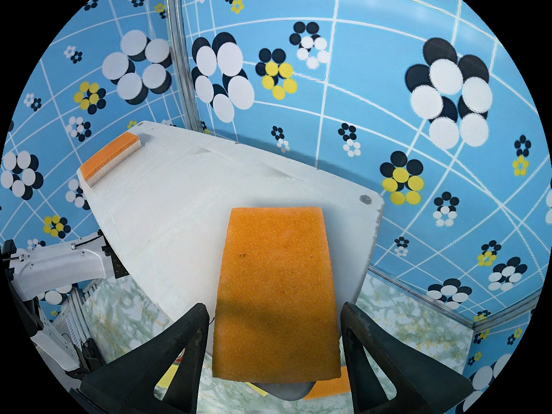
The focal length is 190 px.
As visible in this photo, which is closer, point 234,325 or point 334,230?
point 234,325

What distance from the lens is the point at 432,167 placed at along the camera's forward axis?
0.255 m

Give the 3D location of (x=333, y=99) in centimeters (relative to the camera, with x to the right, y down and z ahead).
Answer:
(10.4, -19.6, 30.1)

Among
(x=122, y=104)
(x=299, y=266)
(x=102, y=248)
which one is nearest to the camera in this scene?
(x=299, y=266)

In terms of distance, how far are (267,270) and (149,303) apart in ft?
1.663

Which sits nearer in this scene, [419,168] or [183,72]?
[419,168]

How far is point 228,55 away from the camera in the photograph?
348 millimetres

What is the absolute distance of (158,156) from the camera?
0.759 feet

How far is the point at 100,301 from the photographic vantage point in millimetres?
374

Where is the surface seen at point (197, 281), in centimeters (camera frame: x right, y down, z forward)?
(-5.7, 5.4, 12.4)

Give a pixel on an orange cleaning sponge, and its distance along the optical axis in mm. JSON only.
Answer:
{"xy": [300, 330], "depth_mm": 86}

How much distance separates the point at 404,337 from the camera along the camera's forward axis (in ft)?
1.103

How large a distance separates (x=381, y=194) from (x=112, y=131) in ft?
2.300

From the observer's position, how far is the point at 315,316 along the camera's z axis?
0.091m

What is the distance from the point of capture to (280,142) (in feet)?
1.475

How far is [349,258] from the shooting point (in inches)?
5.33

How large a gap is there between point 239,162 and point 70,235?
2.033ft

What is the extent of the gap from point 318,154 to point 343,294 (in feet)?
1.120
